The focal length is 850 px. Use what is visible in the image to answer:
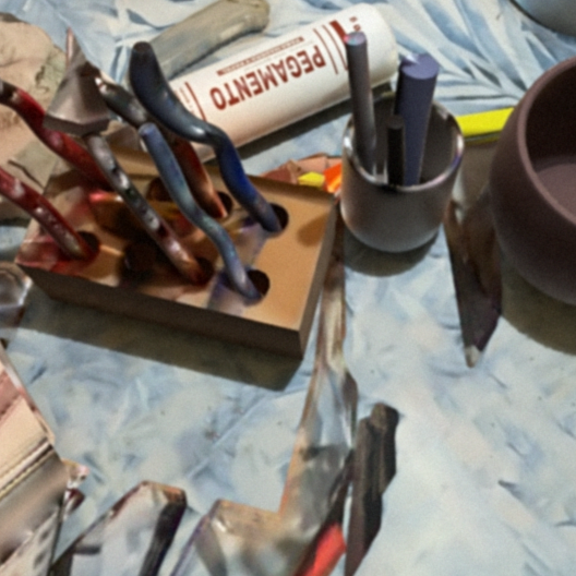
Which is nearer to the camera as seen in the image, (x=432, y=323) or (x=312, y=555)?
(x=312, y=555)

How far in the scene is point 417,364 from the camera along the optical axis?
1.742 feet

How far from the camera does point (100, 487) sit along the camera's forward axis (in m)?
0.51

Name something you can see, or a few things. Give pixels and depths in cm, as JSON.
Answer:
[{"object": "blue handled pliers", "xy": [186, 128], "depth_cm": 40.7}]

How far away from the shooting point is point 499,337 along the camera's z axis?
53.6 cm

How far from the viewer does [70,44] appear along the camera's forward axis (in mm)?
420

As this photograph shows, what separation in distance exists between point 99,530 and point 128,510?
1.9cm

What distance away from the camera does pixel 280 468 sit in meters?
0.51

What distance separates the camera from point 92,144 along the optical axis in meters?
0.42

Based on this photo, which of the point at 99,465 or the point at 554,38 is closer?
the point at 99,465

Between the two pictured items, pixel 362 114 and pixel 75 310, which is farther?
pixel 75 310

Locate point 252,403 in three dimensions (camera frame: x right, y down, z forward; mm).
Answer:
(-21, 69, 525)

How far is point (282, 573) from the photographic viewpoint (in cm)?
48.8

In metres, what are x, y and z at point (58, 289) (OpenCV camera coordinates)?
(-0.140, 0.000, 0.523)

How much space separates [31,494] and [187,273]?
145 mm

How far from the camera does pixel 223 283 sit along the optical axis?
0.48 m

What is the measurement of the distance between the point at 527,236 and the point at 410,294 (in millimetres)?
99

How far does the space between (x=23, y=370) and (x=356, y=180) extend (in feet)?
0.78
